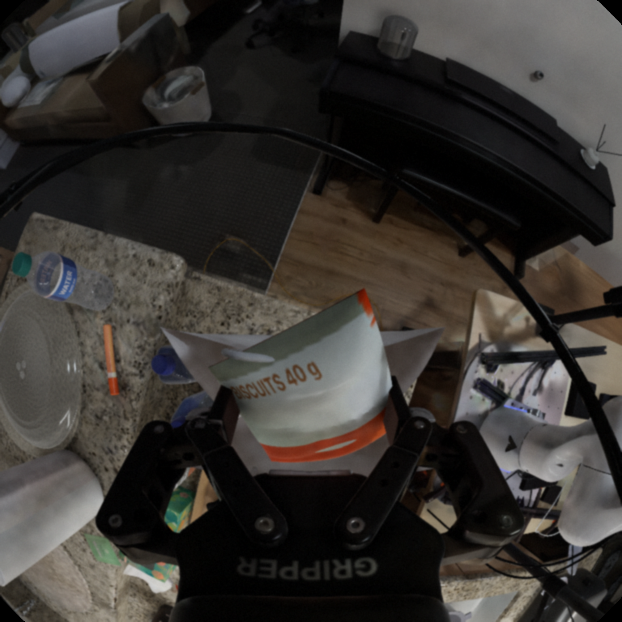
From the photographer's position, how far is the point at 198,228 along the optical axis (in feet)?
4.796

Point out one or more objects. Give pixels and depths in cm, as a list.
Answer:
- clear water bottle [53,285]: 27.6 cm
- bin [201,102]: 137.6 cm

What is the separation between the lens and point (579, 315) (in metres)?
0.509

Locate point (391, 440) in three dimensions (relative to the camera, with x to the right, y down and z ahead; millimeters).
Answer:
(39, 62, 127)

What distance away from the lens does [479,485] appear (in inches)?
3.05

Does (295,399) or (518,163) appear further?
(518,163)

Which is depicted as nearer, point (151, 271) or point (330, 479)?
point (330, 479)

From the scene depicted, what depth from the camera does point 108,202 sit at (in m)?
1.474

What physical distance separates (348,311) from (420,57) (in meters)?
1.240

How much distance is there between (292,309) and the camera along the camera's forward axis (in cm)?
54.9

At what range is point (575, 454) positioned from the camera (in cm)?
30.3

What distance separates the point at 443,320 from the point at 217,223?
131.3 cm

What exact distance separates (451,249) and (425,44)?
108.6cm

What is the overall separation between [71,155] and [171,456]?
0.127 meters

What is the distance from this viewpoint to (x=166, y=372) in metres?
0.351

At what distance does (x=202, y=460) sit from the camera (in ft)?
0.363

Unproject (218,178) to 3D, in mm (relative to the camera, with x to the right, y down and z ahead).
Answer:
(-537, -767, 1511)

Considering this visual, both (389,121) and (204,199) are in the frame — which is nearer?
(389,121)
